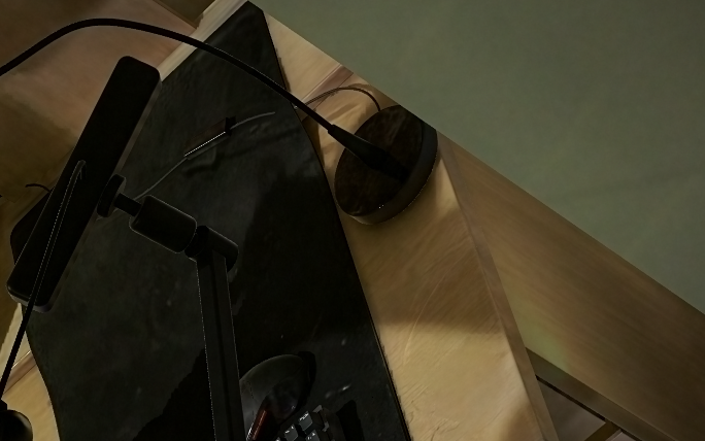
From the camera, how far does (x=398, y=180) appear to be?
267.7 cm

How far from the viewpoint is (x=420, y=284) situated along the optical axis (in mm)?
2617

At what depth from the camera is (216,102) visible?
2962 millimetres

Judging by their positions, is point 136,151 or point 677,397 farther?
point 136,151

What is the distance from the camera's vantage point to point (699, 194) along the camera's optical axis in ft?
5.71

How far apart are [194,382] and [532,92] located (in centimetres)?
118.8

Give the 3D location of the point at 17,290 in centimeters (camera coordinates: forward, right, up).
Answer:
(182.5, -21.5, -4.5)

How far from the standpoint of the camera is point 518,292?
2.65m

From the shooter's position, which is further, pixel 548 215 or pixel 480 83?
pixel 548 215

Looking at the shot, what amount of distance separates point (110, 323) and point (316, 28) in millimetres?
1375

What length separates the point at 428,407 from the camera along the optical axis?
2.53 metres

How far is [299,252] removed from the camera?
2769mm

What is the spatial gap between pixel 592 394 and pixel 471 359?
0.16 m

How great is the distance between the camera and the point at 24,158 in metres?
3.13

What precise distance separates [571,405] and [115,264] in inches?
22.43

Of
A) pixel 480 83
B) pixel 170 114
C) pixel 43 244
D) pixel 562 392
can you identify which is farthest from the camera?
pixel 170 114

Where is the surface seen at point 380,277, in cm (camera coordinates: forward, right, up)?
(266.4, 2.7, -5.4)
